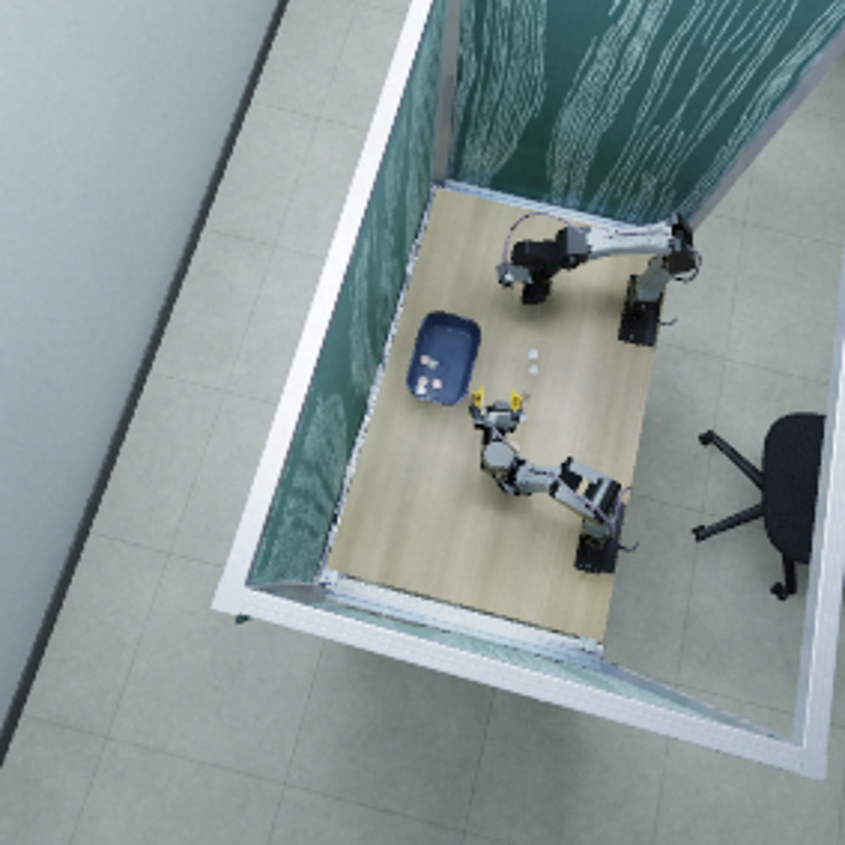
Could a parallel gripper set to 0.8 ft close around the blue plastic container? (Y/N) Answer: Y
